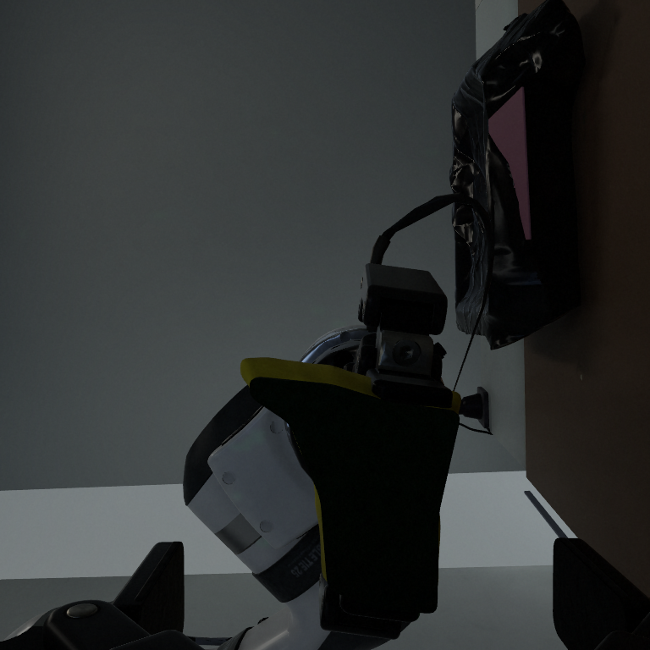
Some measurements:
1. I'm checking: the bin at pixel x=501, y=102 further than 34 centimetres from the camera? (Y/N)
Y.
2. How far does the camera sit from the spot at pixel x=641, y=603, in centimetres?
Approximately 11.8 centimetres.
3. distance from camera to the spot at pixel x=323, y=459, in centimetres?
Approximately 17.4 centimetres.
4. Calculate the distance from the spot at pixel x=542, y=191 to the bin at pixel x=501, y=102. Measure in centimetres.
Approximately 10.7 centimetres.
